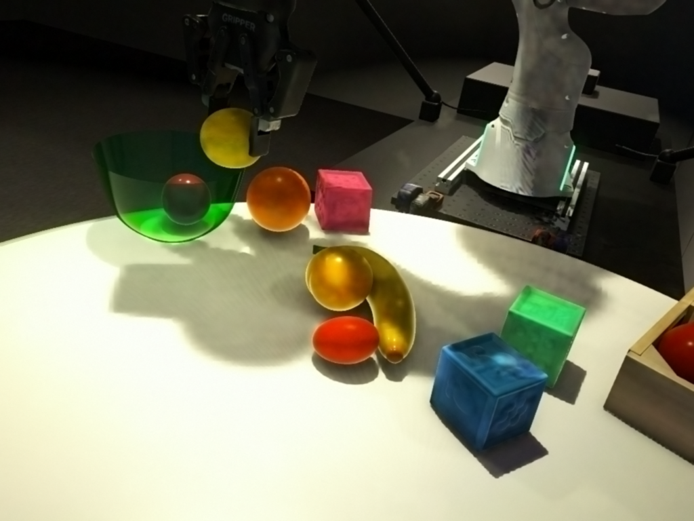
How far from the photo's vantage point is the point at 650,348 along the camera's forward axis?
1.498ft

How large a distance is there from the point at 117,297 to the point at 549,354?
369mm

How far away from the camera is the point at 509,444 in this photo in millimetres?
418

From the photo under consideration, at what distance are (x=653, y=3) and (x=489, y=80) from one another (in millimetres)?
741

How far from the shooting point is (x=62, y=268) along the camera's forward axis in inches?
20.94

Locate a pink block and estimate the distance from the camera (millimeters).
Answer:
(351, 197), 666 millimeters

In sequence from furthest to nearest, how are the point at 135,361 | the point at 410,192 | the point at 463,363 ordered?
the point at 410,192
the point at 135,361
the point at 463,363

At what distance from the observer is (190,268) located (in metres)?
0.562

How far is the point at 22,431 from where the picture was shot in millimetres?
366

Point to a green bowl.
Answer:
[137,164]

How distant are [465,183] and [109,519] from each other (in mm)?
843

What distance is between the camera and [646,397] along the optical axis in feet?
1.444

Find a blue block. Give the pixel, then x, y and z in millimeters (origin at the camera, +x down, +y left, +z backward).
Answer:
[489, 371], at (77, -99, -403)

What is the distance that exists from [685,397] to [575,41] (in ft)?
2.033

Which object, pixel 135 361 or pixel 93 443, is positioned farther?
pixel 135 361

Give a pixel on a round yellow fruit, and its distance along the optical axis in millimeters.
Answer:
[343, 280], 501 millimeters

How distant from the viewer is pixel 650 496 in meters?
0.394

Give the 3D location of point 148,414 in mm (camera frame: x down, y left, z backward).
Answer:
(104, 135, -394)

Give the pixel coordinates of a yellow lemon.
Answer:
(219, 144)

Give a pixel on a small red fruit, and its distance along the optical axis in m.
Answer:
[361, 342], 0.444 m

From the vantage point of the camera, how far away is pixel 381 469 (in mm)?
381

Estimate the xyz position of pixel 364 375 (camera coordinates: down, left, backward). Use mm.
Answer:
(91, -14, -461)

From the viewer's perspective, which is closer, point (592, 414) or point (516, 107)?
point (592, 414)
